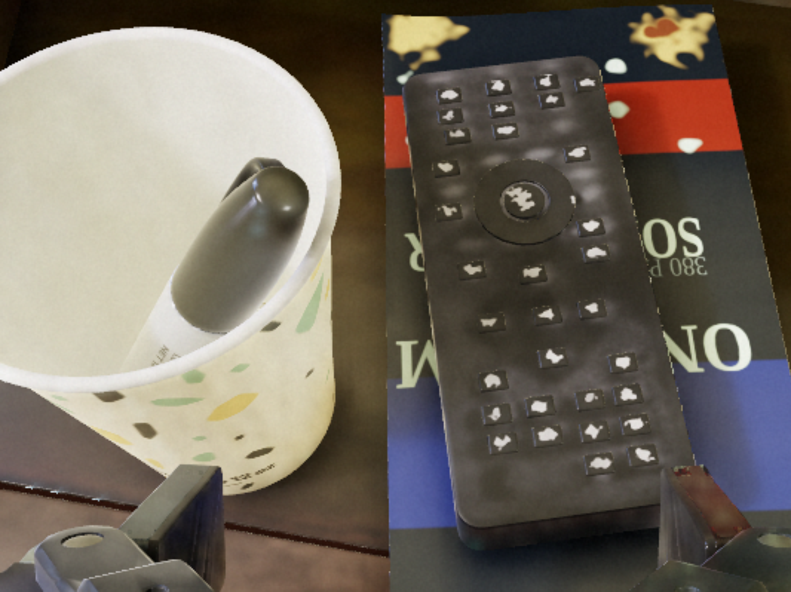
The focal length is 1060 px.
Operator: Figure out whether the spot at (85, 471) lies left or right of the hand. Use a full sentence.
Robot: The lateral correction needed for the spot at (85, 471) is to the left.
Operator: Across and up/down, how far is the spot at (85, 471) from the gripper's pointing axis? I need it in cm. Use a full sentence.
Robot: To line the gripper up with the spot at (85, 471) in its own frame, it should move 11 cm to the left and 3 cm down.
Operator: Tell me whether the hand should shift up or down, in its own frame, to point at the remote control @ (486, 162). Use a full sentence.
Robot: In the gripper frame, pointing straight at the remote control @ (486, 162) requires the gripper to move up.
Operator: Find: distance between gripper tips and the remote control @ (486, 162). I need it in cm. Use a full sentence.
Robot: Measured from the fingertips, the remote control @ (486, 162) is 12 cm away.
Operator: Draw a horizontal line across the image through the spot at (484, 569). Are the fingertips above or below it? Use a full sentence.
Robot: The fingertips appear above the spot at (484, 569) in the image.
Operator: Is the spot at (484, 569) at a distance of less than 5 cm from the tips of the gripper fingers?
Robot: no
